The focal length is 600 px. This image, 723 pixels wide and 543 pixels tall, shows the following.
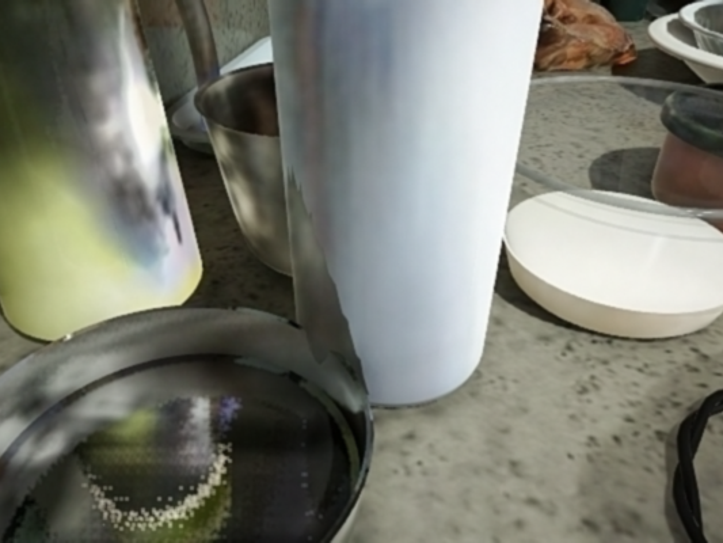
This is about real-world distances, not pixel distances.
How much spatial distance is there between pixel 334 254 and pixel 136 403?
9.9 cm

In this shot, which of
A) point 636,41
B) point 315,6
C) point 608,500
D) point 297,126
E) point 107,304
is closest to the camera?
point 315,6

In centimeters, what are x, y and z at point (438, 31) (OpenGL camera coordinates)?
(1.7, 5.4, -13.5)

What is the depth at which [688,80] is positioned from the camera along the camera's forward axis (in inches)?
20.45

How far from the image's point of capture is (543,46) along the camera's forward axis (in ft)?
1.631

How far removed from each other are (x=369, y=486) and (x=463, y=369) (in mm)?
54

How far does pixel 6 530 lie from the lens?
0.176m

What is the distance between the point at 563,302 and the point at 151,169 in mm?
172

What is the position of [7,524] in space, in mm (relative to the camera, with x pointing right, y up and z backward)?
(-107, -76, -177)

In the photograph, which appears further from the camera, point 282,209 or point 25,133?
point 282,209

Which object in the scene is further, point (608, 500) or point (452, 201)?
point (608, 500)

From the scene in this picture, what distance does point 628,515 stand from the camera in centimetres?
18.5

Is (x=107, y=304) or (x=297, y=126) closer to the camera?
(x=297, y=126)

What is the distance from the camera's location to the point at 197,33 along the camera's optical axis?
0.281 metres

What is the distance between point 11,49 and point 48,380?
11.0 centimetres

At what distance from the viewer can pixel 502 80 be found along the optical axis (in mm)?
151

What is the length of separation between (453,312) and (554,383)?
0.064 metres

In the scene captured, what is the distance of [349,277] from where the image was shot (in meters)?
0.182

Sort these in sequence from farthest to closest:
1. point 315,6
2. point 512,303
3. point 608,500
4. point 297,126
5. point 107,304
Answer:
point 512,303, point 107,304, point 608,500, point 297,126, point 315,6

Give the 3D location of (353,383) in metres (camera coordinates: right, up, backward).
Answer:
(-0.003, -0.036, -0.195)

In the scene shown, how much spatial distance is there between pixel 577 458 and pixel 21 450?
187mm

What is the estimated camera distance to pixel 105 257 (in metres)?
0.224

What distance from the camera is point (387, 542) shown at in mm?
177
